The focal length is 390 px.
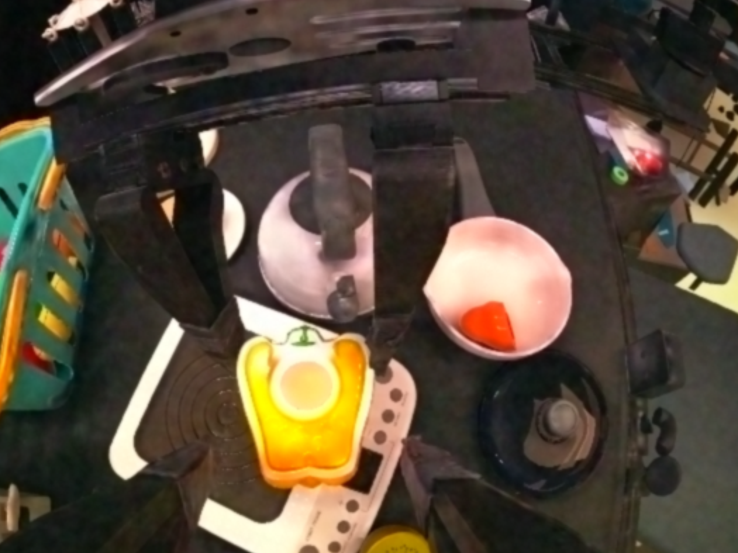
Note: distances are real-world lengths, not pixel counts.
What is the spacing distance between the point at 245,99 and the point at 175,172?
0.04 m

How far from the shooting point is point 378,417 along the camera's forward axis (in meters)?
0.24

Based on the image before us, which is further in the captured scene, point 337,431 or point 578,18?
point 578,18

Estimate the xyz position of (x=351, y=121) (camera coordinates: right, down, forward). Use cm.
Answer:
(-1.7, -16.7, 40.1)

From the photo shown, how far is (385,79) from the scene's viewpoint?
8.9 cm

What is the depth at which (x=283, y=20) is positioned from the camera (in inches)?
3.22

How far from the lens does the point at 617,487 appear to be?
0.775 ft

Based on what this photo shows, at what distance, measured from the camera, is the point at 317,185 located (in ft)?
0.68

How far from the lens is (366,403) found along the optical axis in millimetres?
127

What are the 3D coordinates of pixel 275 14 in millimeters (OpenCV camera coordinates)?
(-21, -62, 77)

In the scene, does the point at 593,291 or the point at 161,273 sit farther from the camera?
the point at 593,291

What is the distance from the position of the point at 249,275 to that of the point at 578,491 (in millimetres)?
314

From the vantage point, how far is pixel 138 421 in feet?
0.72

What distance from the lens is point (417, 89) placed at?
0.09 meters

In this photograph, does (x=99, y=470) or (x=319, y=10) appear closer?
(x=319, y=10)

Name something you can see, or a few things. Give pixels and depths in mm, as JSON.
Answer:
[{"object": "teal basket", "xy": [7, 386], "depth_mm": 149}, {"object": "round toy kettle", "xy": [317, 266], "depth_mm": 253}, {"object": "black round toy pot lid", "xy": [527, 425], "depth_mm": 248}]

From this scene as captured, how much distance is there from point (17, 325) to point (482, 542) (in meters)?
0.25

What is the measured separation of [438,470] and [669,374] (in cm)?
24.6
